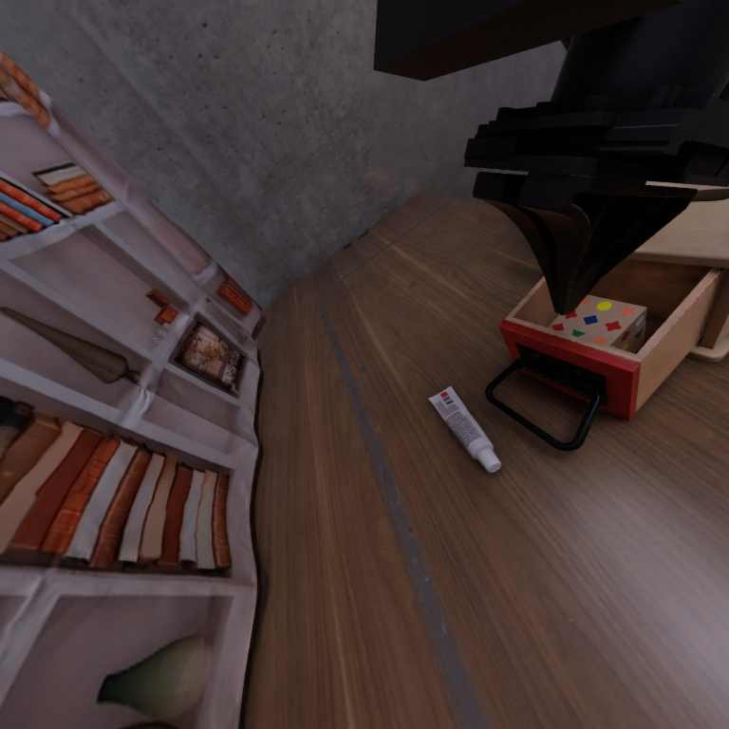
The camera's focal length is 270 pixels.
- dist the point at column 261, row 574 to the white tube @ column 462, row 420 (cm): 31.9
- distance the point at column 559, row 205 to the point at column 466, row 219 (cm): 64.5
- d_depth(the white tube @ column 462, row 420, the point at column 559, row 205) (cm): 21.1
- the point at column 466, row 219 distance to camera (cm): 65.1
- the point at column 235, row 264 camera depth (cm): 93.5
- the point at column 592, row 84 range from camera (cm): 10.1
